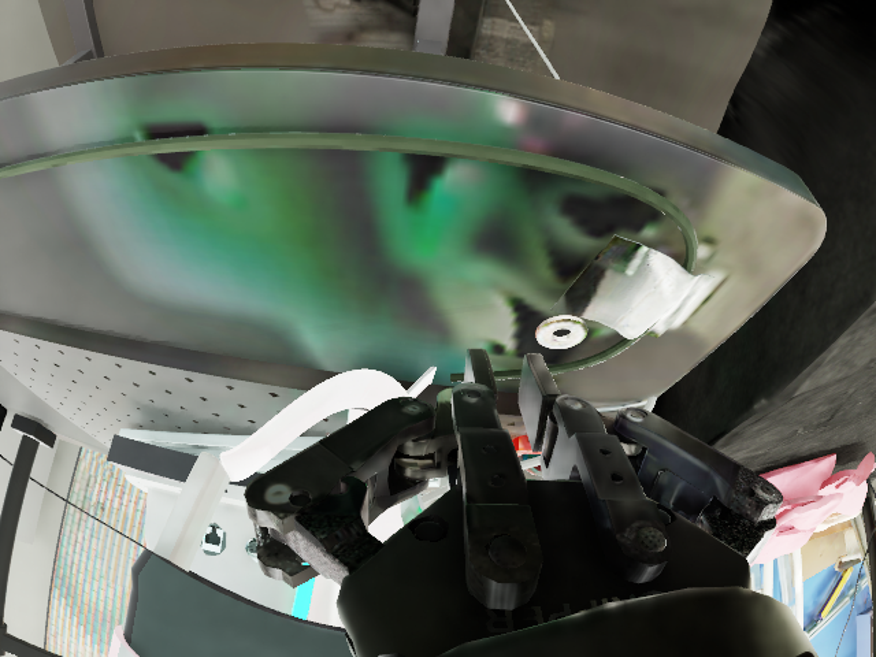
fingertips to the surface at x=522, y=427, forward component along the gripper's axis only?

45 millimetres.

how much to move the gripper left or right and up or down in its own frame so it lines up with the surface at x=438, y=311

25 millimetres left, then 25 millimetres up.

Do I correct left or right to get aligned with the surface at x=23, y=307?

Left.

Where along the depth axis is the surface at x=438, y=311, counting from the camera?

166 millimetres.

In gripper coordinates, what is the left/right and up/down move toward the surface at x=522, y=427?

19 millimetres right, then 52 millimetres down.

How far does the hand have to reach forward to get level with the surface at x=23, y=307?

18 millimetres.

